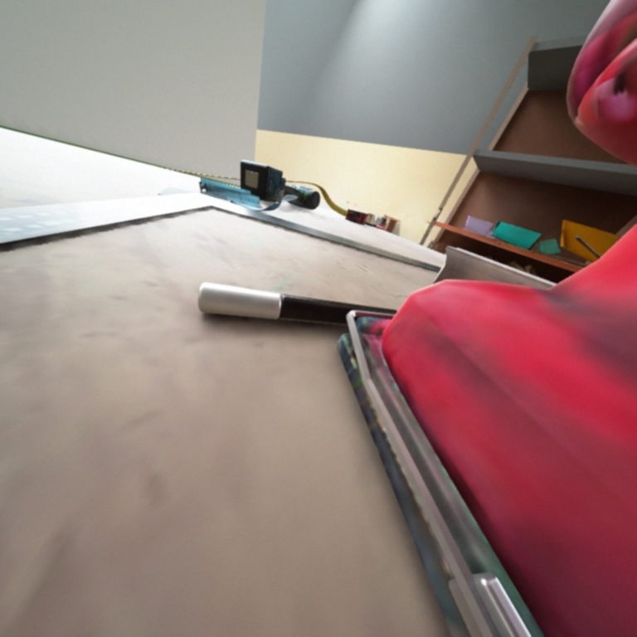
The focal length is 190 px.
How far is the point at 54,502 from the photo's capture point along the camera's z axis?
39 mm

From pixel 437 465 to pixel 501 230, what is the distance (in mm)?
1744

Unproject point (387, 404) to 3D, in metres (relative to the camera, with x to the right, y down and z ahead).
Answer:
(0.023, 0.029, 0.064)

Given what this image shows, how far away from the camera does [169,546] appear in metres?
0.039

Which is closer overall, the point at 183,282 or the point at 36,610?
the point at 36,610

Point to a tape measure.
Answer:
[349, 215]

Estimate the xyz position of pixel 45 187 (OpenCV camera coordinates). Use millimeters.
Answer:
(-251, -121, 175)

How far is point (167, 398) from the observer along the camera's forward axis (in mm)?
60

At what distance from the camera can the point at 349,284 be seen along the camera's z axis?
18.7 centimetres

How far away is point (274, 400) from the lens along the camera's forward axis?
70 millimetres

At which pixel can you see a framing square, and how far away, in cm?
(11, 221), 11.0 cm

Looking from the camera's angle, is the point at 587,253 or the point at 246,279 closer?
the point at 246,279

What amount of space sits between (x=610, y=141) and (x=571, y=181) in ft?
6.446

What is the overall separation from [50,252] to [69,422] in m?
0.114

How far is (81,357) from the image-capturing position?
6.4 centimetres

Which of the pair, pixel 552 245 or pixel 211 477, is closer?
pixel 211 477

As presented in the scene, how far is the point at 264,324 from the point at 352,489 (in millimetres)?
77

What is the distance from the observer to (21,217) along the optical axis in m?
0.116

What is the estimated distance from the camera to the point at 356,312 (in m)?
0.089
